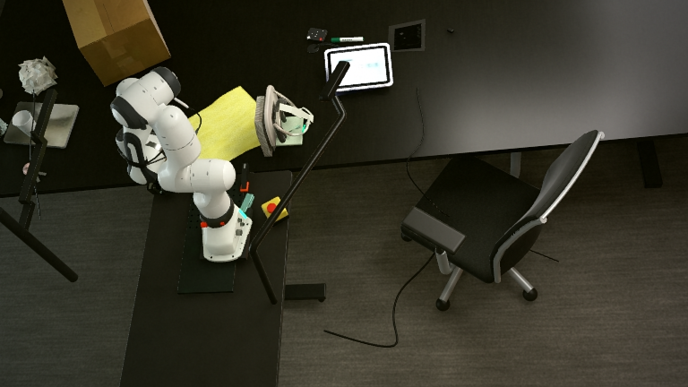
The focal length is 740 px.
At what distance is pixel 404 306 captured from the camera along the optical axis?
3364 millimetres

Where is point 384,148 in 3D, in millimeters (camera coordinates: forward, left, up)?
(2927, -162, 180)

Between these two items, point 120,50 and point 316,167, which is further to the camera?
point 120,50

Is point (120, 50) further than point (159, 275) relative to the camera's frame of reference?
Yes

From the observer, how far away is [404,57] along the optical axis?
10.317ft

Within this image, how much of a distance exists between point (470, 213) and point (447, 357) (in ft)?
2.113

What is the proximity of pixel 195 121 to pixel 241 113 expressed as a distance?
0.201 meters

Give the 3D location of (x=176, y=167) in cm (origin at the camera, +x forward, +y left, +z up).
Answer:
(228.8, 52.3, 7.9)

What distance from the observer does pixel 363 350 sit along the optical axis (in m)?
3.290

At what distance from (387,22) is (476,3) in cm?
39.9

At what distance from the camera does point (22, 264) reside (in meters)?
3.797

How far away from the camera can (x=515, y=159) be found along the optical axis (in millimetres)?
3159

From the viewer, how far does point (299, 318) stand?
11.200 feet

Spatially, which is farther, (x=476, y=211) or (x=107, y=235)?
(x=107, y=235)

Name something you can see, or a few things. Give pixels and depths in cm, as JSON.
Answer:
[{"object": "brown cardboard box", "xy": [118, 37], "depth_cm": 314.1}, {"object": "crumpled white ball", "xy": [36, 75], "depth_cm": 330.0}, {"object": "chair", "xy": [490, 194], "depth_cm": 316.8}]

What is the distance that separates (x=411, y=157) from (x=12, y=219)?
144.8cm

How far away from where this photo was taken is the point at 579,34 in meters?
3.065

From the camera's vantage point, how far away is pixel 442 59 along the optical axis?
3.109 metres
